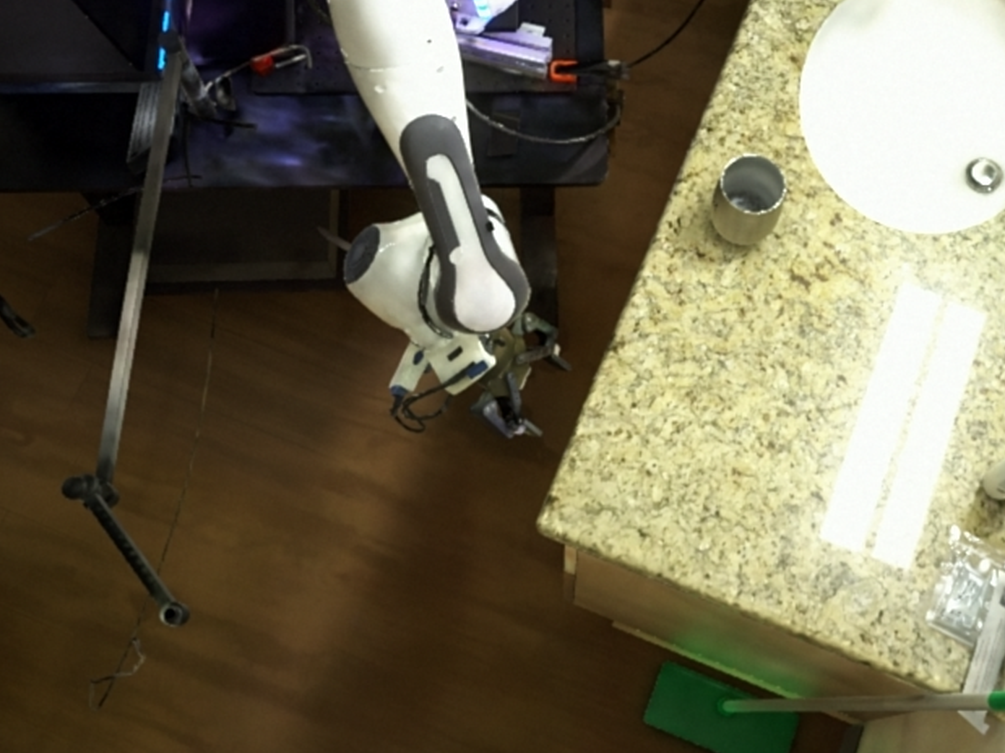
For my lab report, what is the width of the silver metal cup at x=741, y=200?

roughly 0.3 feet

depth from camera for the silver metal cup at x=741, y=200

roughly 5.2 feet

